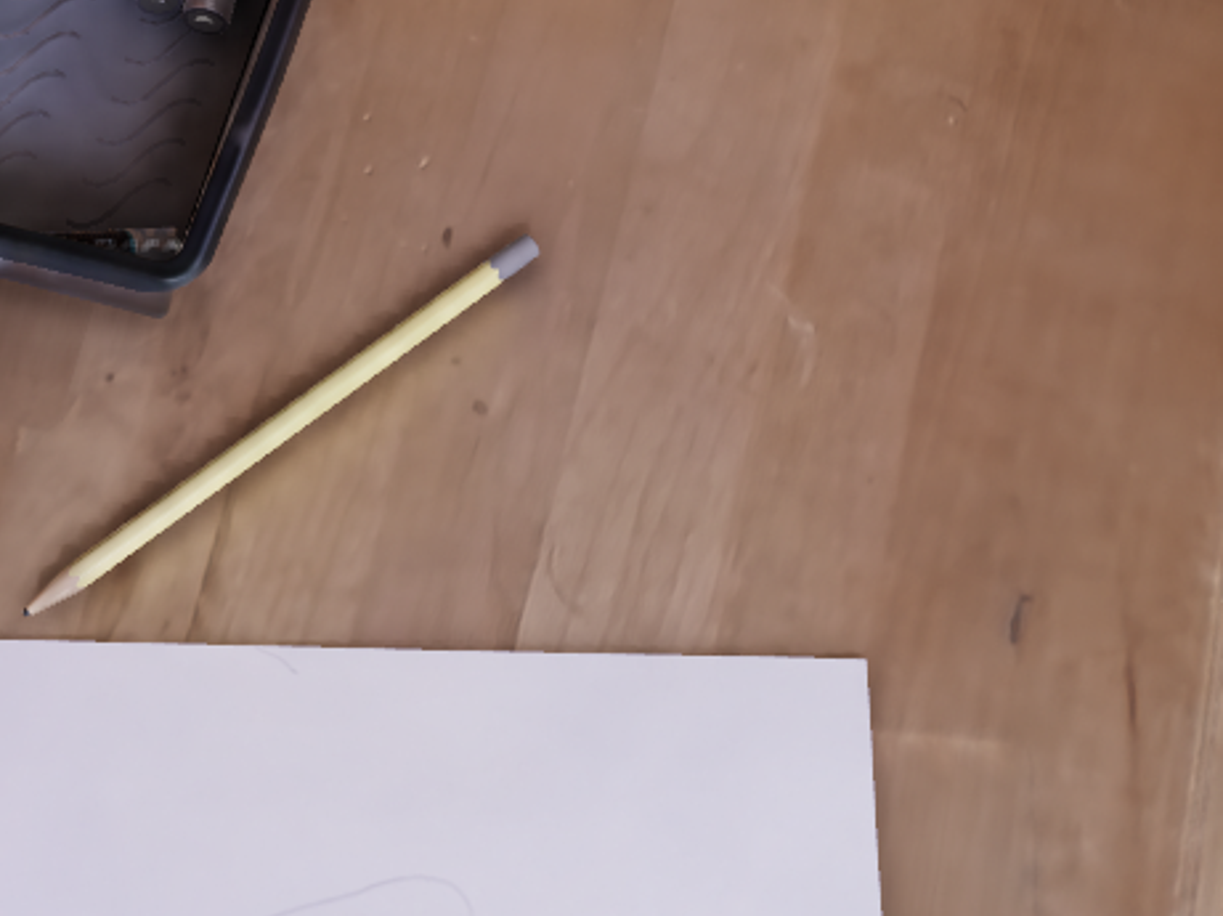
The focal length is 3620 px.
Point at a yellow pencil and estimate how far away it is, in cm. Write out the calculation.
Pixel: (200, 479)
Edges: (24, 614), (533, 241)
Size in the image = √((533 − 24)² + (614 − 241)²) = 631 px
Actual size ≈ 17.6 cm
Depth = focal length × actual size / size in the image = 3620 × 17.6 / 631 = 101.0 cm
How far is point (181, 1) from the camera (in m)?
1.039
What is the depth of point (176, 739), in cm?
93.6
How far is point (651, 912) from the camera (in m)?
0.910
